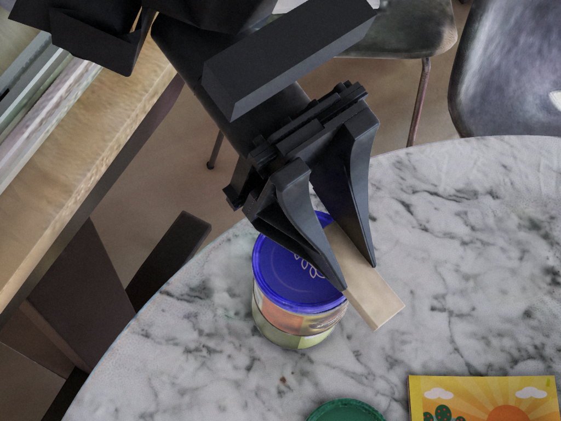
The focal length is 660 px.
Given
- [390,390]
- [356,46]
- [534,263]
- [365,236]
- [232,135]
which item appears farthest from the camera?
[356,46]

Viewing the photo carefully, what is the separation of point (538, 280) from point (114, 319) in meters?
0.724

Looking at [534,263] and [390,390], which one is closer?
[390,390]

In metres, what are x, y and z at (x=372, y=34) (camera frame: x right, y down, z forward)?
(0.164, -0.311, 1.162)

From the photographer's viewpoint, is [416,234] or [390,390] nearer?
[390,390]

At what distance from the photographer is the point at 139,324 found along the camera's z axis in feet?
2.021

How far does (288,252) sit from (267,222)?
0.075 m

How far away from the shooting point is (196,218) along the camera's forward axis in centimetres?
136.4

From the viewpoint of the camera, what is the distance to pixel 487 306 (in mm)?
643

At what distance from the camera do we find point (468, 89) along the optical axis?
3.444 feet

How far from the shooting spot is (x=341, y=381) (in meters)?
0.603

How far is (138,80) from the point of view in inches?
30.41

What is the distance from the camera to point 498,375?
0.614m

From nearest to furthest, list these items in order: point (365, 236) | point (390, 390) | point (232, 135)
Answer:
point (232, 135), point (365, 236), point (390, 390)

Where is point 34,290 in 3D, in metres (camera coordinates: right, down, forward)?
(-0.298, 0.097, 0.795)

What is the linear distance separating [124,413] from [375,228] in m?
0.300

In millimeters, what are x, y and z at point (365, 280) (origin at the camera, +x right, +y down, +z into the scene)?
(57, 47, 441)

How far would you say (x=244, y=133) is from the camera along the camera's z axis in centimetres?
39.3

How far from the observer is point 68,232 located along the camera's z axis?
0.761 m

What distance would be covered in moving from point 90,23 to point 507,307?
0.470m

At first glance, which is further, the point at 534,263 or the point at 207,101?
the point at 534,263

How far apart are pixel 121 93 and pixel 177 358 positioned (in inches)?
12.92

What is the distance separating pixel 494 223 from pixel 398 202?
0.102 m
